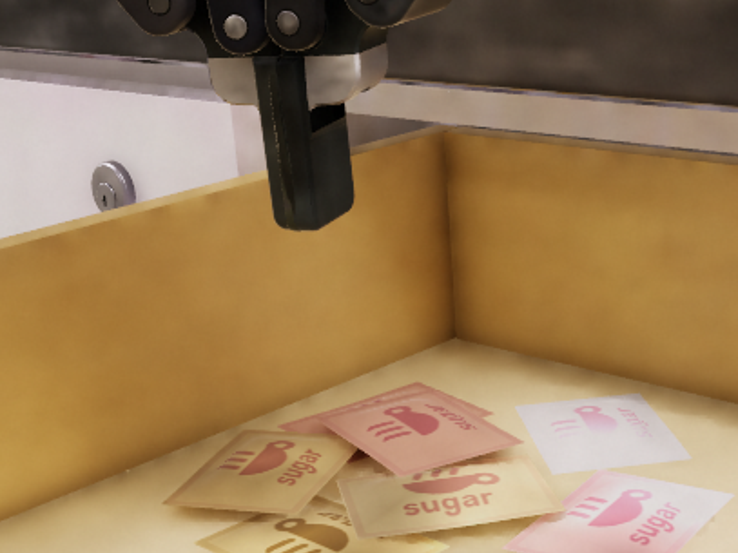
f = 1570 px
Prompt: Which is closer: the sugar packets at (595, 533), the point at (106, 486)?
A. the sugar packets at (595, 533)
B. the point at (106, 486)
Response: A

Prompt: Need depth of the packet at (327, 550) from the camera.
A. 218 mm
B. 430 mm
Response: B

Prompt: The packet at (327, 550) from the point at (697, 347), distance?
A. 92 mm
B. 163 mm
Response: B

Prompt: distance from camera to the point at (320, 533)?
A. 953 mm
B. 440 mm
Response: B

